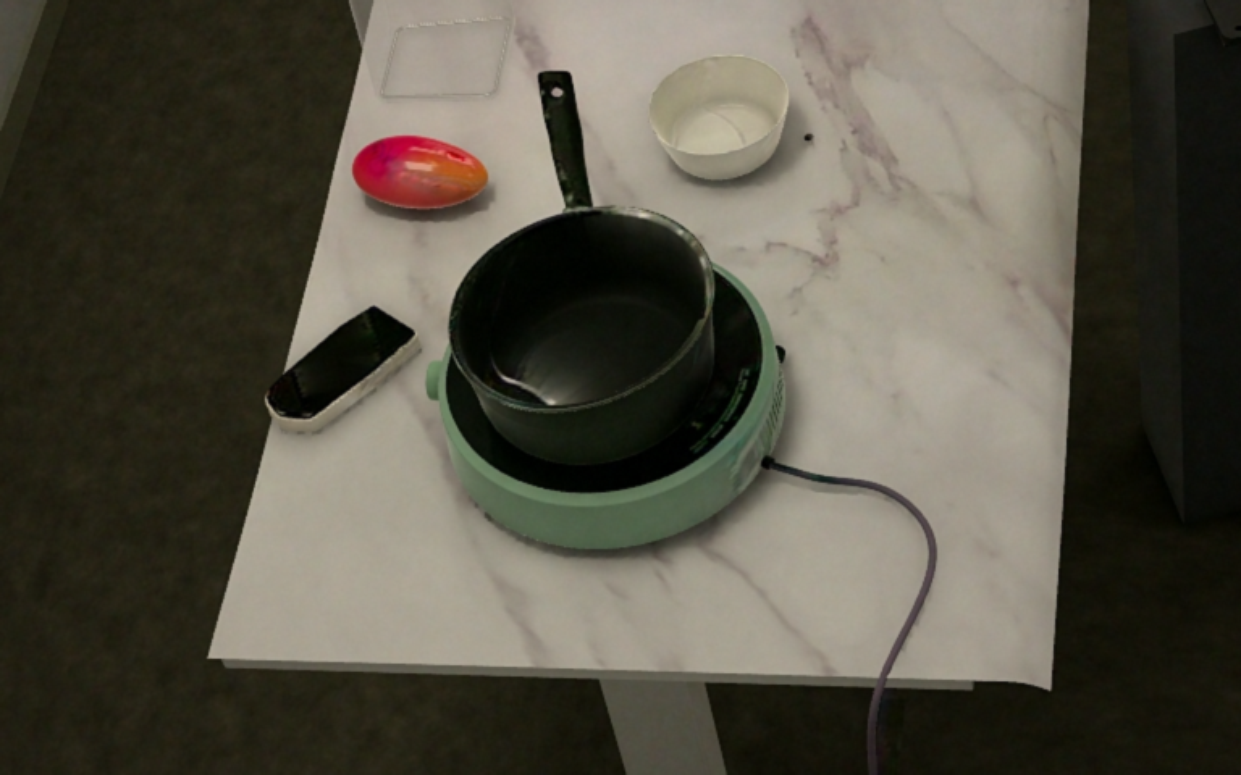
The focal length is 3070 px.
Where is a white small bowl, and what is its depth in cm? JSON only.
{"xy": [736, 97], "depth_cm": 264.2}
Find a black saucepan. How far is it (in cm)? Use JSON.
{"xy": [608, 351], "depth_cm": 240.7}
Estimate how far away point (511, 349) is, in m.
2.422
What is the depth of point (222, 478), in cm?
341.3
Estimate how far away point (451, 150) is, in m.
2.600
